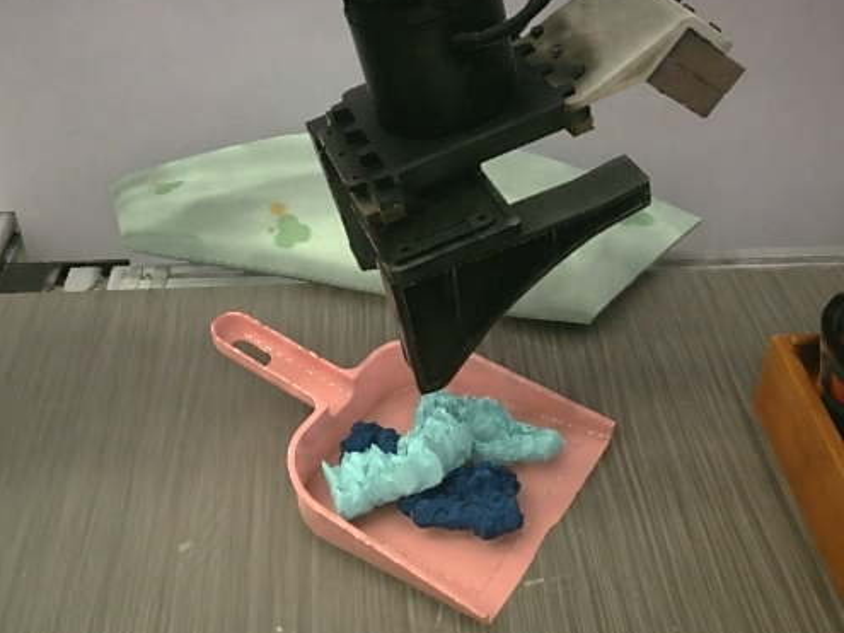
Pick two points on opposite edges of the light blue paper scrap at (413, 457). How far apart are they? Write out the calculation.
True size ≈ 7.5 cm
Edge pixels: (332, 495), (470, 431)
Apparent size = sqrt((470 - 332)^2 + (495 - 431)^2) = 152 px
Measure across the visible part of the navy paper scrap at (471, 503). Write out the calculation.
True size ≈ 5.5 cm
Edge pixels: (410, 518), (518, 493)
Apparent size = sqrt((518 - 410)^2 + (518 - 493)^2) = 111 px
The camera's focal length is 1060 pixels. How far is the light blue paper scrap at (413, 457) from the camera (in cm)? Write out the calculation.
Depth = focal length * true size / apparent size = 1060 * 7.5 / 152 = 52.3 cm
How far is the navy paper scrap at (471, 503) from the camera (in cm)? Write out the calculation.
Depth = focal length * true size / apparent size = 1060 * 5.5 / 111 = 52.5 cm
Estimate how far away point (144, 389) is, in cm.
61.3
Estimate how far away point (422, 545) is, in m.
0.505
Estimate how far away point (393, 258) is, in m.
0.385
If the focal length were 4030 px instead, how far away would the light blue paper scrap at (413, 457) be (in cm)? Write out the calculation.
Depth = focal length * true size / apparent size = 4030 * 7.5 / 152 = 198.8 cm
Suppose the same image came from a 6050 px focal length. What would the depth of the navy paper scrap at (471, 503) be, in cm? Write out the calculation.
Depth = focal length * true size / apparent size = 6050 * 5.5 / 111 = 299.8 cm
